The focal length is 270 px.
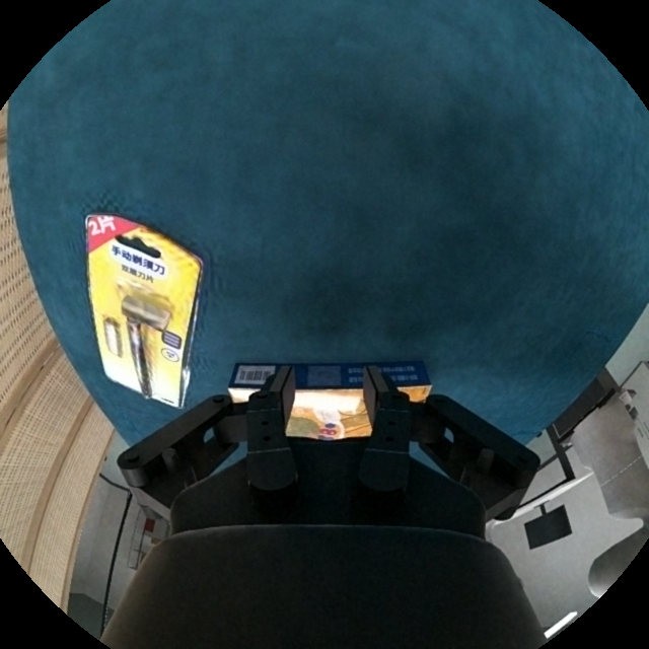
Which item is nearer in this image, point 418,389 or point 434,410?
point 434,410

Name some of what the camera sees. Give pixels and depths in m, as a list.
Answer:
- razor (151, 307): 0.157 m

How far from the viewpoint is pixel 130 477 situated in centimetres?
5.7

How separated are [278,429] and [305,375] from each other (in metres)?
0.12

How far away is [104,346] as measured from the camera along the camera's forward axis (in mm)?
194

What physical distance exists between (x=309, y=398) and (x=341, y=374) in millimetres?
29

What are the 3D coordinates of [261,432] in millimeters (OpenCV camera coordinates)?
(-20, 33, 77)

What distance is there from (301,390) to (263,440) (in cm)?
11.4

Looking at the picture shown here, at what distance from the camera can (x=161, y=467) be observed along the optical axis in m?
0.07

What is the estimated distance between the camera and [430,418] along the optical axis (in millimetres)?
101

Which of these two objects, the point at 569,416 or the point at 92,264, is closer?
the point at 92,264

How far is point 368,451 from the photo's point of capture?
0.210 ft

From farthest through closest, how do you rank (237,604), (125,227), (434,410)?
(125,227) → (434,410) → (237,604)

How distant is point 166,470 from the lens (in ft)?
0.23

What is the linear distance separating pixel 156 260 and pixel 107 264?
0.05 meters

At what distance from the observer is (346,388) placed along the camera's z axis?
0.18m

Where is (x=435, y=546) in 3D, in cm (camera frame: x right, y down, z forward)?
(1.3, 2.6, 2.2)

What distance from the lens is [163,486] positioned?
0.201ft
